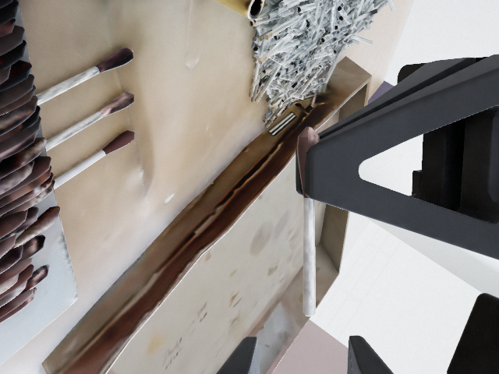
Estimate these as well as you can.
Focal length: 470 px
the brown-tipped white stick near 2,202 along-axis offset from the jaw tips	5.2 centimeters.
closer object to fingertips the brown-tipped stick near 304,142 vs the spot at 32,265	The brown-tipped stick near 304,142.
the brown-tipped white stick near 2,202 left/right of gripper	Left.
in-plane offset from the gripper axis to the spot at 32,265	10.9 centimeters left / 2.4 centimeters down.
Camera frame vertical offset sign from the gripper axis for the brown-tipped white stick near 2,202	Up.
